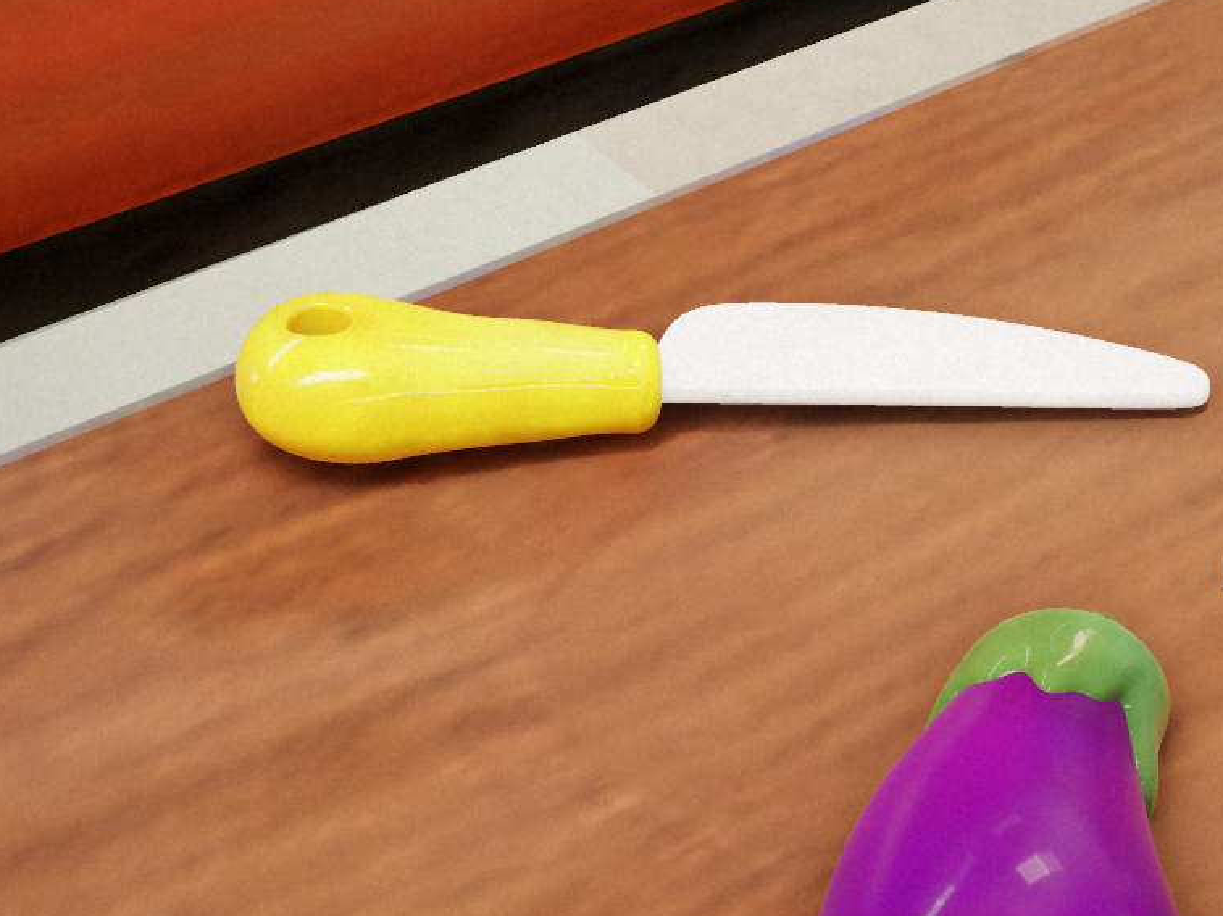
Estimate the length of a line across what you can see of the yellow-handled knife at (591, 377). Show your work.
True span: about 13.1 cm
Endpoints: (235, 377), (1208, 377)
Span in pixels = 1208 - 235 = 973 px
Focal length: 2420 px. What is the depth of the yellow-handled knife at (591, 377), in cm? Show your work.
Distance = focal length * true span / span in pixels = 2420 * 13.1 / 973 = 32.6 cm
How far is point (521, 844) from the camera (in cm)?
26.8
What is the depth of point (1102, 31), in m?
0.414
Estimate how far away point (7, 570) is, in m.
0.303
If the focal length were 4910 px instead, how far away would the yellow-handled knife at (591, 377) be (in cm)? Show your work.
Distance = focal length * true span / span in pixels = 4910 * 13.1 / 973 = 66.1 cm
